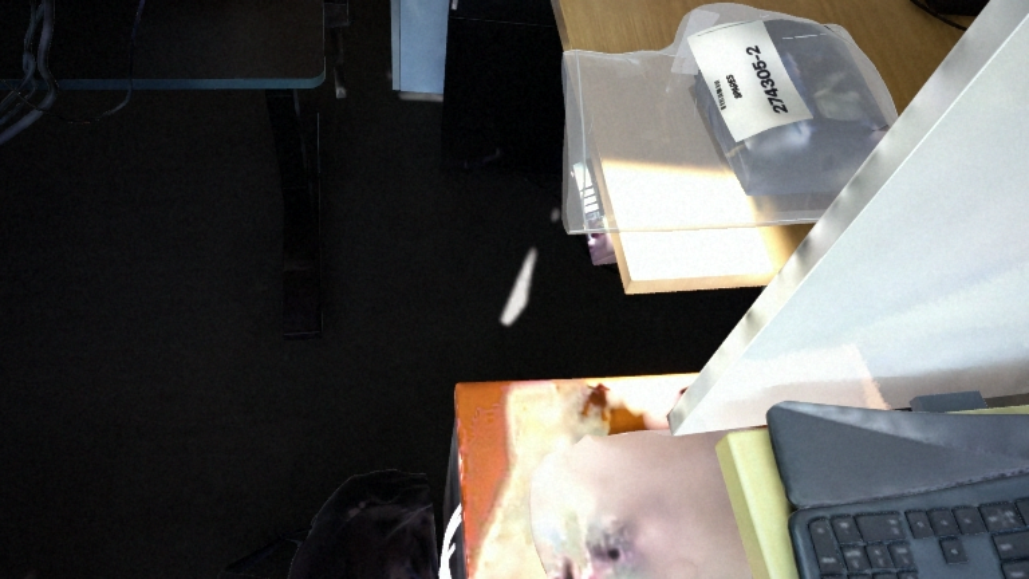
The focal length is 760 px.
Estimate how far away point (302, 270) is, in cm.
155.0
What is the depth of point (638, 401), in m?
0.941
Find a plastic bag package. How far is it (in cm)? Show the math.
Position in the image: (773, 93)
Endpoints: (565, 120), (896, 112)
Size in the image = sqrt((896 - 565)^2 + (120 - 112)^2) = 331 px
Physical size ≈ 33.3 cm
Depth = focal length * physical size / size in the image = 760 * 33.3 / 331 = 76.5 cm
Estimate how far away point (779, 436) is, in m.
0.553
